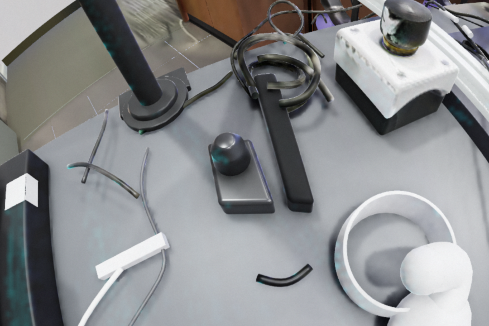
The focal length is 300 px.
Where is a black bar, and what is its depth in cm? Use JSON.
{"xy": [281, 135], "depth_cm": 21.5}
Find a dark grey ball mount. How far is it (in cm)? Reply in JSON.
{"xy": [228, 158], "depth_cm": 19.0}
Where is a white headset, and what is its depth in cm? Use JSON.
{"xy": [440, 294], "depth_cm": 13.5}
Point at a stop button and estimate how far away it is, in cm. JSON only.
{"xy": [391, 54], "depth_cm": 19.1}
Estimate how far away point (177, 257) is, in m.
0.209
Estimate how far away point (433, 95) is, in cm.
20.2
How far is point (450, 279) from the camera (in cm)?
12.2
